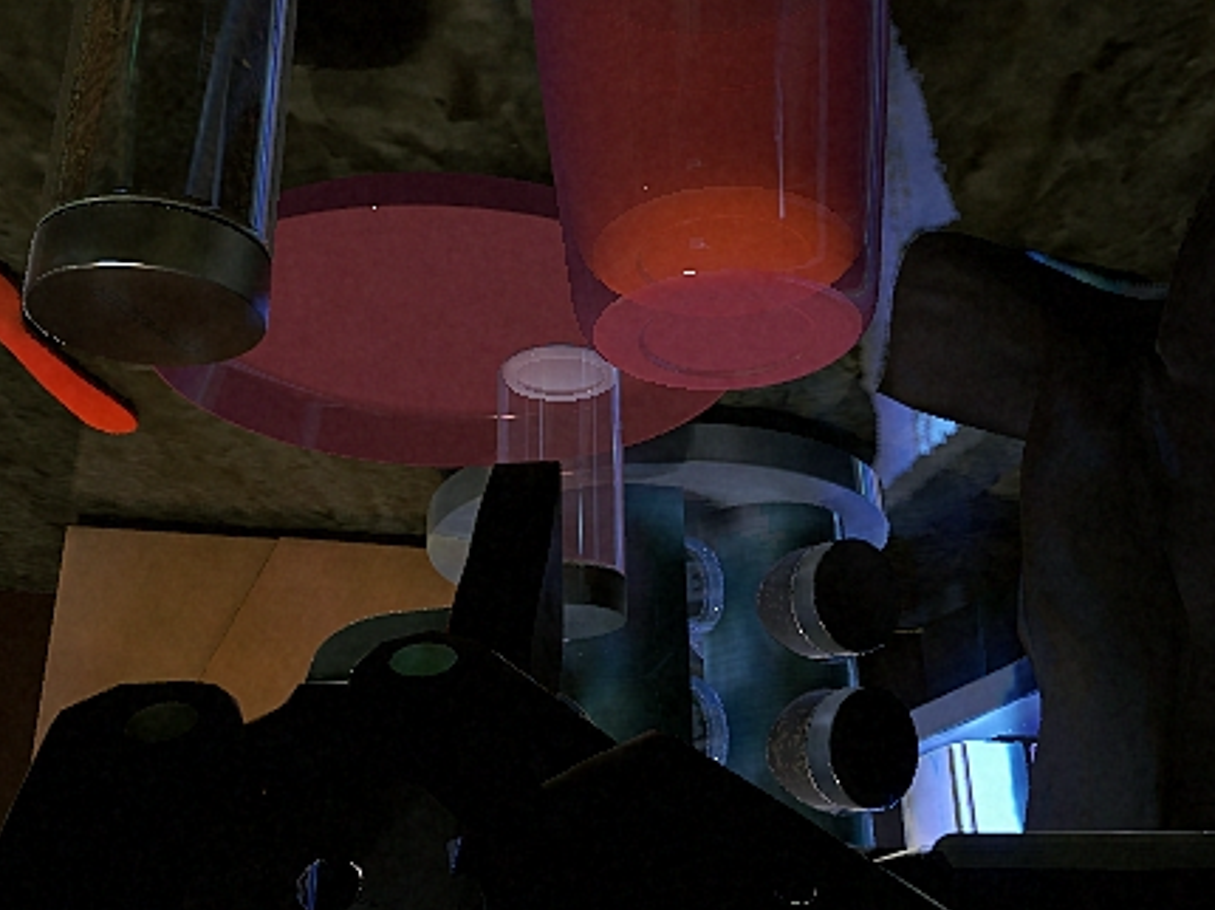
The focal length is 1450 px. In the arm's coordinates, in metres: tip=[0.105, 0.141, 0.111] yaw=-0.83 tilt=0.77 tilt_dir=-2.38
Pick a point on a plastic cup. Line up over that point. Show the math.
Plastic cup: pixel (767, 12)
Going straight down, the gripper lands: above the image
Error right in the image ~ -0.008 m
Error up in the image ~ -0.051 m
Image right, in the arm's axes = (cos(yaw), sin(yaw)) = (cos(-0.83), sin(-0.83)) = (0.675, -0.738)
Image up, in the arm's axes = (-sin(yaw), cos(yaw)) = (0.738, 0.675)
Move = error right * image right + error up * image up = -0.008 * (0.675, -0.738) + (-0.051) * (0.738, 0.675) = (-0.043, -0.029) m
Target = tip + move = (0.105, 0.141) + (-0.043, -0.029) = (0.062, 0.112) m
Distance to move = sqrt((-0.043)**2 + (-0.029)**2) = 0.052 m
Lined up before the move (within 0.02 m)? 0.052 >= 0.02, so no
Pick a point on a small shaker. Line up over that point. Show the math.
Small shaker: pixel (182, 103)
Going straight down, the gripper lands: above the image
Error right in the image ~ -0.117 m
Error up in the image ~ -0.069 m
Image right, in the arm's axes = (cos(yaw), sin(yaw)) = (cos(-0.83), sin(-0.83)) = (0.675, -0.738)
Image up, in the arm's axes = (-sin(yaw), cos(yaw)) = (0.738, 0.675)
Move = error right * image right + error up * image up = -0.117 * (0.675, -0.738) + (-0.069) * (0.738, 0.675) = (-0.130, 0.040) m
Target = tip + move = (0.105, 0.141) + (-0.130, 0.040) = (-0.025, 0.181) m
Distance to move = sqrt((-0.130)**2 + 0.040**2) = 0.136 m
Lined up before the move (within 0.02 m)? 0.136 >= 0.02, so no
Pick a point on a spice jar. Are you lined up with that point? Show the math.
Spice jar: pixel (880, 761)
Going straight down, the gripper lands: above the image
Error right in the image ~ 0.051 m
Error up in the image ~ -0.369 m
Image right, in the arm's axes = (cos(yaw), sin(yaw)) = (cos(-0.83), sin(-0.83)) = (0.675, -0.738)
Image up, in the arm's axes = (-sin(yaw), cos(yaw)) = (0.738, 0.675)
Move = error right * image right + error up * image up = 0.051 * (0.675, -0.738) + (-0.369) * (0.738, 0.675) = (-0.238, -0.287) m
Target = tip + move = (0.105, 0.141) + (-0.238, -0.287) = (-0.133, -0.146) m
Distance to move = sqrt((-0.238)**2 + (-0.287)**2) = 0.373 m
Lined up (within 0.02 m)? 0.373 >= 0.02, so no
